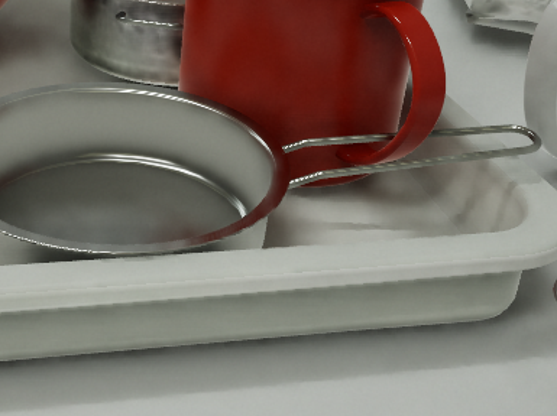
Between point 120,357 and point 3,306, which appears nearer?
point 3,306

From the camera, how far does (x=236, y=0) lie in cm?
26.6

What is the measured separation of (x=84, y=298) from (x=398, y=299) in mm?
87

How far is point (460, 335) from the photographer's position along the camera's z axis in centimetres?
25.1

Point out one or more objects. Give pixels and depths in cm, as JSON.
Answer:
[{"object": "small steel pan", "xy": [6, 197], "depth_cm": 26.7}]

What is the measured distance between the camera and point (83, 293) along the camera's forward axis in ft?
0.65

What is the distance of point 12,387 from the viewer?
209 mm

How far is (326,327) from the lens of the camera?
238mm

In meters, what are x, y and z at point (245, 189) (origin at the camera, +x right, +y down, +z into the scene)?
(-0.011, -0.006, 0.279)

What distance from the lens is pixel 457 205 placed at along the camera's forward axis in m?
0.29

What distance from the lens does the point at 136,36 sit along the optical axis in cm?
34.2

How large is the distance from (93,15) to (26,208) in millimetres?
116

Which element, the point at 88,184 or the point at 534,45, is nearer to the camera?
the point at 88,184

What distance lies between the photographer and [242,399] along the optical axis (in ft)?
0.71

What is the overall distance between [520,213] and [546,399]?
5.4 centimetres

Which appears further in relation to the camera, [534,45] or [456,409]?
[534,45]

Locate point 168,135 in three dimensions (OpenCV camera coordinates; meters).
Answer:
(-0.037, -0.025, 0.292)

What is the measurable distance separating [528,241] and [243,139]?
90mm
